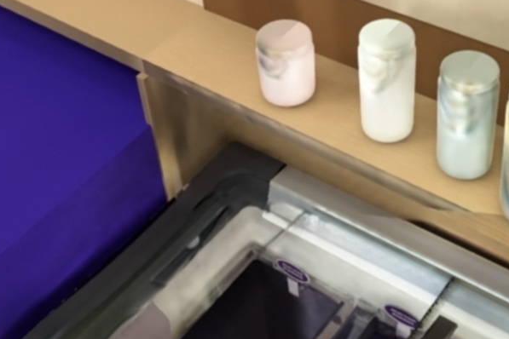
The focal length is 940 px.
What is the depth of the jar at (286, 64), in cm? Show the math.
Real size ≈ 12.5 cm
Edge pixels: (281, 19), (291, 105)
Size in pixels = √((291 − 281)² + (105 − 19)²) = 87 px
Depth = focal length × real size ÷ size in pixels = 940 × 12.5 ÷ 87 = 135.1 cm
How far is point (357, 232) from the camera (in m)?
1.55
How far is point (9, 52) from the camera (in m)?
1.75
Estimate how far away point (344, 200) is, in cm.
159.6
